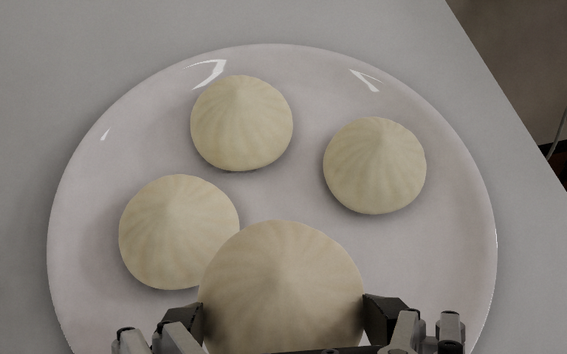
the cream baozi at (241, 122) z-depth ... 32.5 centimetres
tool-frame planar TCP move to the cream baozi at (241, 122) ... Left: 2.4 centimetres, then up: 10.0 centimetres
